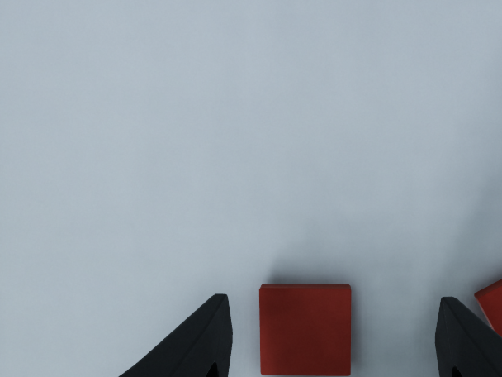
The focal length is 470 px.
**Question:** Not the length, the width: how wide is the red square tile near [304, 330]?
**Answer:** roughly 2.5 cm

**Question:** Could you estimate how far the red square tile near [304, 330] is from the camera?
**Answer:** roughly 13.1 cm

